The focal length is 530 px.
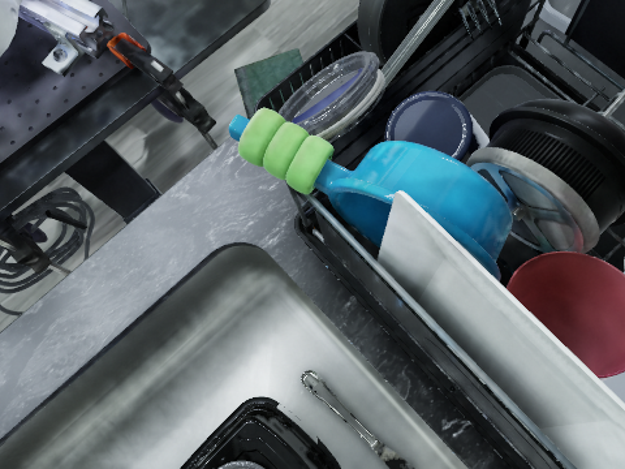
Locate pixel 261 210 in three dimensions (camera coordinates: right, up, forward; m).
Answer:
(-0.052, 0.024, 0.533)

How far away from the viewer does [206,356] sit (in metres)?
0.64

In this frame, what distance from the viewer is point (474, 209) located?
0.950 feet

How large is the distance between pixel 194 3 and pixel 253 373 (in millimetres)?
459

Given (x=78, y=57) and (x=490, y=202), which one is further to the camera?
(x=78, y=57)

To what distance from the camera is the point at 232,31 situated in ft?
2.13

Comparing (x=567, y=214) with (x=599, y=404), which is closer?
(x=599, y=404)

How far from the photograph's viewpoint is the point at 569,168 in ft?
0.95

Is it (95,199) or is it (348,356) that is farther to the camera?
(95,199)

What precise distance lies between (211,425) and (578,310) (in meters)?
0.43

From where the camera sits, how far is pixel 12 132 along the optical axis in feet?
2.02

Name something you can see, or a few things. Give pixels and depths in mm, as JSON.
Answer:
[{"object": "black ribbed rack", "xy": [520, 9], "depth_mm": 441}, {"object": "clear round lid", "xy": [354, 76], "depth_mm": 375}, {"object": "black dish rack", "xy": [375, 292], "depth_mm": 399}]

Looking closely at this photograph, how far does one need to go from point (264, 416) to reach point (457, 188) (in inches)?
15.53

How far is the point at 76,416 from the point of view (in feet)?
2.01

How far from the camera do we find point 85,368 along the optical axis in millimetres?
511

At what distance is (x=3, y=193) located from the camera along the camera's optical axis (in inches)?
23.88

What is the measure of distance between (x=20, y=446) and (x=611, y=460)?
556 mm

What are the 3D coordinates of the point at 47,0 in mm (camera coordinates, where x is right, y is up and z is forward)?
(-314, 277, 631)
